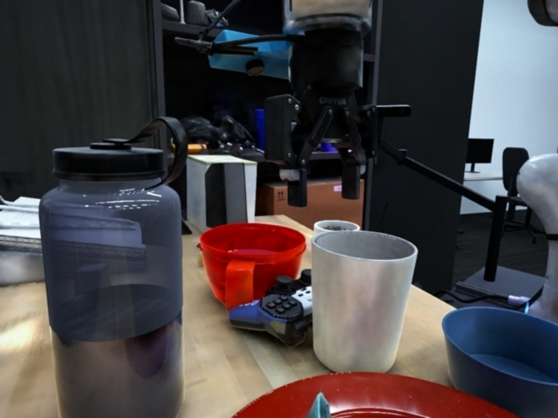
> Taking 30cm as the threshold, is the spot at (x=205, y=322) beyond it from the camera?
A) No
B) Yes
B)
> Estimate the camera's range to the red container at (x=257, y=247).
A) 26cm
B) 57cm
B)
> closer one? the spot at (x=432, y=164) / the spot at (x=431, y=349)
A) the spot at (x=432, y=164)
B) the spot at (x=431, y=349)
B)
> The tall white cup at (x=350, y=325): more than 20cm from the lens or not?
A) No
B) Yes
B)
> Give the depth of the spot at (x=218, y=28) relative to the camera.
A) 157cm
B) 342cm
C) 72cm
A)
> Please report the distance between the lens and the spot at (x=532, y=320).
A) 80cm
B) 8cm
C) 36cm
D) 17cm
C)
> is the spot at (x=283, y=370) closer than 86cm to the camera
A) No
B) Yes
B)
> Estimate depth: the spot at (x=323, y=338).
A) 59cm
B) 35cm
B)
